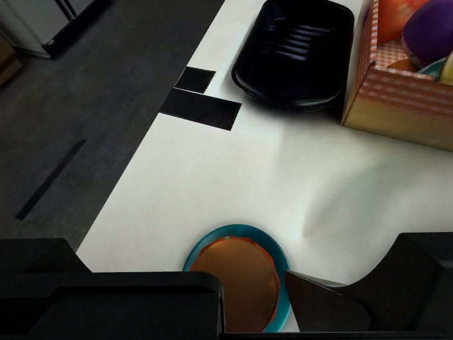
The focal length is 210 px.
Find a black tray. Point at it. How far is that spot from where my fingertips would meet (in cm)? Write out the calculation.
Where the fingertips would meet: at (233, 275), depth ≈ 14.9 cm
Black tray: at (308, 35), depth ≈ 35.3 cm
Forward = object depth - fingertip depth = 35.3 - 14.9 = 20.4 cm
Right of the fingertips ≈ 13.2 cm
Down from the fingertips ≈ -30.7 cm
Straight-line distance = sqrt(forward^2 + right^2 + down^2) = sqrt(20.4^2 + 13.2^2 + (-30.7)^2) = 39.2 cm
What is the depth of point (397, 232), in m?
0.21
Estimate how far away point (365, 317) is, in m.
0.06
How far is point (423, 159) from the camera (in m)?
0.24
